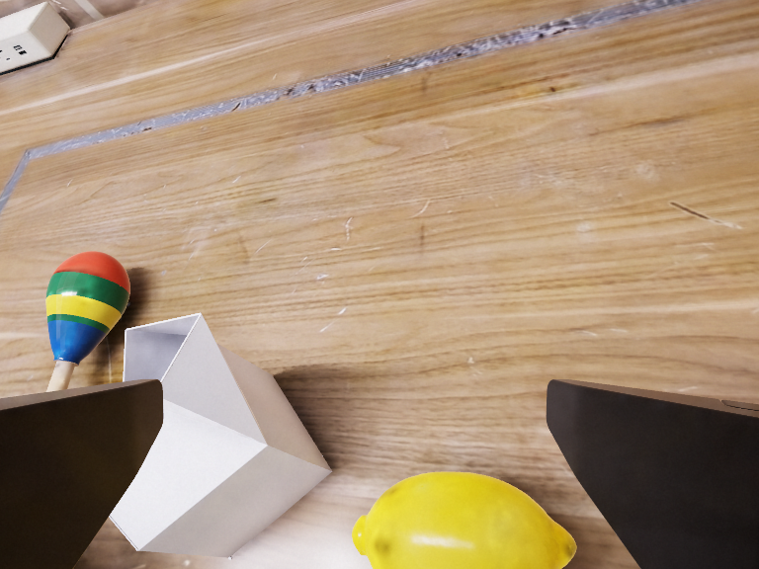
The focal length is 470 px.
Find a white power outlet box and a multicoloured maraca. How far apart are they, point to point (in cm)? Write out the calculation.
White power outlet box: pixel (33, 46), depth ≈ 68.2 cm
Multicoloured maraca: pixel (97, 300), depth ≈ 35.5 cm
Offset in the image plane ≈ 44.4 cm
Depth offset = 68.2 - 35.5 = 32.7 cm
Total distance = √(offset in the image plane² + depth offset²) = √(44.4² + 32.7²) = 55.1 cm
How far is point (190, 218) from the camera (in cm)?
42.8
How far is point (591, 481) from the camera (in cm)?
8.7
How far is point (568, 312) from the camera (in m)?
0.277
